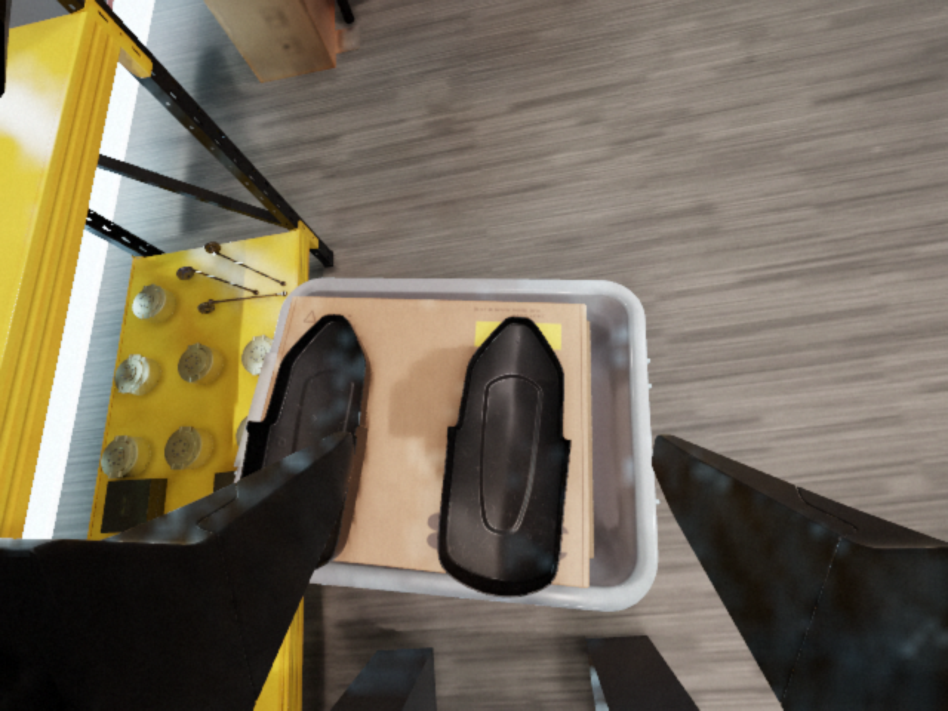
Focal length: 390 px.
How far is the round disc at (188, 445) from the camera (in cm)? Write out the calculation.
Physical span ≈ 9.6 cm
Endpoints: (188, 426), (188, 469)
Span in pixels = 469 − 426 = 43 px
Depth = focal length × physical span ÷ span in pixels = 390 × 9.6 ÷ 43 = 87.1 cm
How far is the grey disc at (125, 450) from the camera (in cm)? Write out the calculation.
Physical span ≈ 9.4 cm
Endpoints: (125, 435), (125, 476)
Span in pixels = 476 − 435 = 41 px
Depth = focal length × physical span ÷ span in pixels = 390 × 9.4 ÷ 41 = 89.4 cm
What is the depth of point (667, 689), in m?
0.68
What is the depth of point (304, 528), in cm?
8.4
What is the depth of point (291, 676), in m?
0.78
